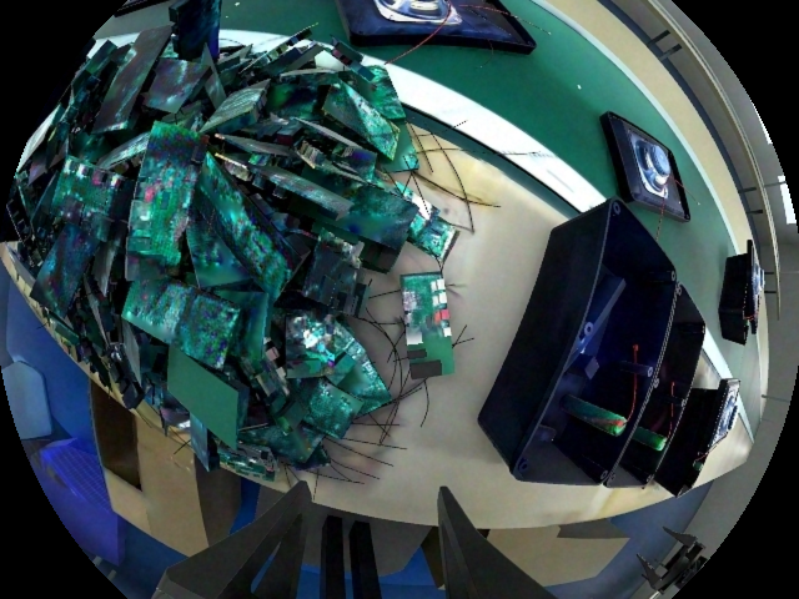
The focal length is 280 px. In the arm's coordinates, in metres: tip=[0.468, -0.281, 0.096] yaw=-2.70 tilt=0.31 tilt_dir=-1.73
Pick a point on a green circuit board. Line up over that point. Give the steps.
Green circuit board: pixel (432, 311)
Where the gripper would land: (360, 405)
Error right in the image ≈ 0.054 m
Error up in the image ≈ 0.074 m
Image right, in the arm's axes = (cos(yaw), sin(yaw)) = (cos(-2.70), sin(-2.70)) = (-0.904, -0.427)
Image up, in the arm's axes = (-sin(yaw), cos(yaw)) = (0.427, -0.904)
Move = error right · image right + error up · image up = 0.054 · (-0.904, -0.427) + 0.074 · (0.427, -0.904) = (-0.017, -0.090) m
Target = tip + move = (0.468, -0.281) + (-0.017, -0.090) = (0.451, -0.371) m
Length of the move = √((-0.017)² + (-0.090)²) = 0.092 m
Already lined up (within 0.02 m)? 0.092 ≥ 0.02, so no
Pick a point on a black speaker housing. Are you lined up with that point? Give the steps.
Black speaker housing: pixel (634, 177)
Where the gripper would land: (360, 405)
Error right in the image ≈ 0.357 m
Error up in the image ≈ 0.248 m
Image right, in the arm's axes = (cos(yaw), sin(yaw)) = (cos(-2.70), sin(-2.70)) = (-0.904, -0.427)
Image up, in the arm's axes = (-sin(yaw), cos(yaw)) = (0.427, -0.904)
Move = error right · image right + error up · image up = 0.357 · (-0.904, -0.427) + 0.248 · (0.427, -0.904) = (-0.217, -0.377) m
Target = tip + move = (0.468, -0.281) + (-0.217, -0.377) = (0.251, -0.658) m
Length of the move = √((-0.217)² + (-0.377)²) = 0.435 m
Lined up (within 0.02 m)? 0.435 ≥ 0.02, so no
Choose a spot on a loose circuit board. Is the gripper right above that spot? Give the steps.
Loose circuit board: pixel (90, 242)
Where the gripper would land: (360, 405)
Error right in the image ≈ -0.166 m
Error up in the image ≈ 0.118 m
Image right, in the arm's axes = (cos(yaw), sin(yaw)) = (cos(-2.70), sin(-2.70)) = (-0.904, -0.427)
Image up, in the arm's axes = (-sin(yaw), cos(yaw)) = (0.427, -0.904)
Move = error right · image right + error up · image up = -0.166 · (-0.904, -0.427) + 0.118 · (0.427, -0.904) = (0.200, -0.036) m
Target = tip + move = (0.468, -0.281) + (0.200, -0.036) = (0.668, -0.317) m
Length of the move = √(0.200² + (-0.036)²) = 0.203 m
Lined up (within 0.02 m)? 0.203 ≥ 0.02, so no
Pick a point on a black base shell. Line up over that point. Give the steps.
Black base shell: pixel (584, 373)
Where the gripper would land: (360, 405)
Error right in the image ≈ 0.202 m
Error up in the image ≈ 0.013 m
Image right, in the arm's axes = (cos(yaw), sin(yaw)) = (cos(-2.70), sin(-2.70)) = (-0.904, -0.427)
Image up, in the arm's axes = (-sin(yaw), cos(yaw)) = (0.427, -0.904)
Move = error right · image right + error up · image up = 0.202 · (-0.904, -0.427) + 0.013 · (0.427, -0.904) = (-0.177, -0.098) m
Target = tip + move = (0.468, -0.281) + (-0.177, -0.098) = (0.291, -0.379) m
Length of the move = √((-0.177)² + (-0.098)²) = 0.202 m
Already lined up (within 0.02 m)? 0.202 ≥ 0.02, so no
